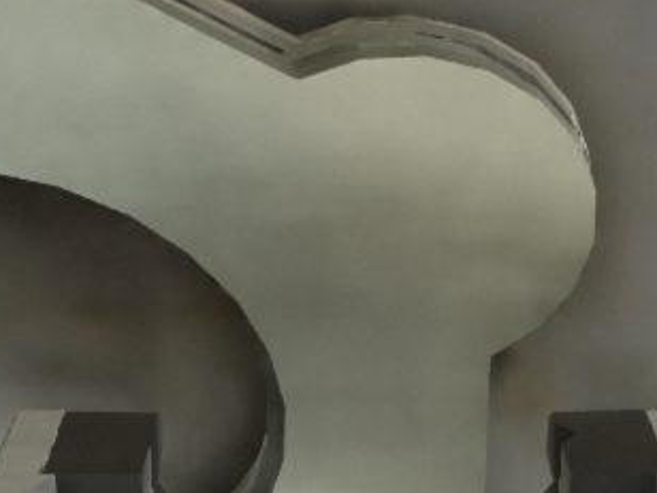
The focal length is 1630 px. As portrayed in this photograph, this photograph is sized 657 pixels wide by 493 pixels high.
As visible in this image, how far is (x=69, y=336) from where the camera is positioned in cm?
18.0

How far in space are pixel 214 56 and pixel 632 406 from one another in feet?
0.228

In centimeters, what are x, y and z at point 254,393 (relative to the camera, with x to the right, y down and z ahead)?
(-0.8, 1.7, 18.4)

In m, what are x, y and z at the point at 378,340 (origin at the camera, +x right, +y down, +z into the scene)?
(0.005, 0.009, 0.164)

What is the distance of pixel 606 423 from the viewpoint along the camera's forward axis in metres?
0.164

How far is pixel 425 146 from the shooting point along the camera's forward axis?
0.494 ft

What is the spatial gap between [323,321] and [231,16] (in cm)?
3.3

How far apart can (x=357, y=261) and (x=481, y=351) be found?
0.056 feet

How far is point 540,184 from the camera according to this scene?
0.153 m

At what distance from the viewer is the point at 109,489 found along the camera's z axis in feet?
0.506

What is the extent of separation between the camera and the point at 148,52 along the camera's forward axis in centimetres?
14.5

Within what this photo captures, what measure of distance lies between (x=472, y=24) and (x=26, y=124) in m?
0.043

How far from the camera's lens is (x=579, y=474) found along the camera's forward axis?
15.3 cm

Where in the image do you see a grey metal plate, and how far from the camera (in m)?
(470, 231), 0.156 m

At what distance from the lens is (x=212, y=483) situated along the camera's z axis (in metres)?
0.193
